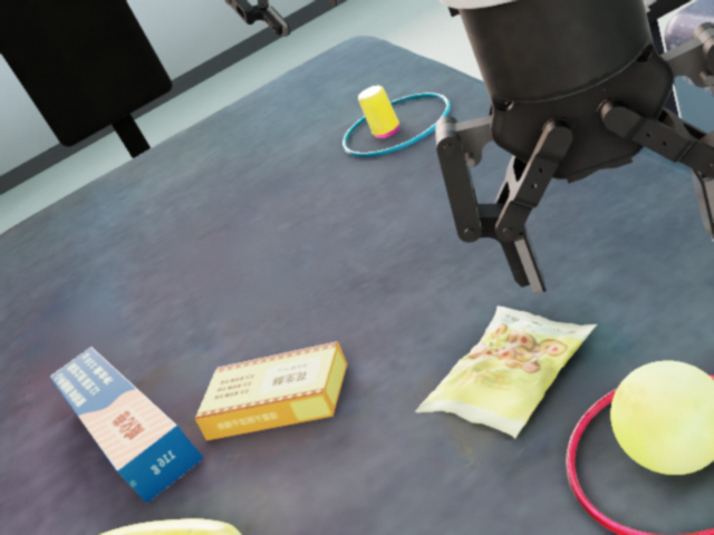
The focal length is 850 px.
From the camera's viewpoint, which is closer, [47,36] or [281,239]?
[281,239]

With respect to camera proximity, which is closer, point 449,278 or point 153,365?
point 449,278

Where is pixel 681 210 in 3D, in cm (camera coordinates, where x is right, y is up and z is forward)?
(27.1, 4.8, 70.7)

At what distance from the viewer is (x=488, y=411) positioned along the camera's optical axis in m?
0.602

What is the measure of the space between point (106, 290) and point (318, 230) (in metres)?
0.288

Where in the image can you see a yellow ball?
(647, 430)

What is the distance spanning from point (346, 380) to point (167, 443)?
0.498ft

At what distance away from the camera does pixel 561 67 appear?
34.7 cm

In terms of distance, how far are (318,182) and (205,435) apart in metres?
0.416

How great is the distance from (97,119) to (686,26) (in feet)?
5.017

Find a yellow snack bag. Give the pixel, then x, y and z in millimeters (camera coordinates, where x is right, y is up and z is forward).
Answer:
(505,386), at (106, -85, 605)

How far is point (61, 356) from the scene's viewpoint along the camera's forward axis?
0.940 metres

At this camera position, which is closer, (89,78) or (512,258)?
(512,258)

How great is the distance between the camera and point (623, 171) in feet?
2.586

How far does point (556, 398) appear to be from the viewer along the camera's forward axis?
0.593 metres

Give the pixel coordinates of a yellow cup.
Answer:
(379, 100)

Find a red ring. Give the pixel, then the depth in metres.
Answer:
(596, 514), 0.498 metres

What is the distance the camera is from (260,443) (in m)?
0.683

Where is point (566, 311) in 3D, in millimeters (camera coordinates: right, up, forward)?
(164, -34, 662)

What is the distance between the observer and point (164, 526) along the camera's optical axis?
1.962 feet

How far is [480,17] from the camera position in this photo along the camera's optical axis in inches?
13.81
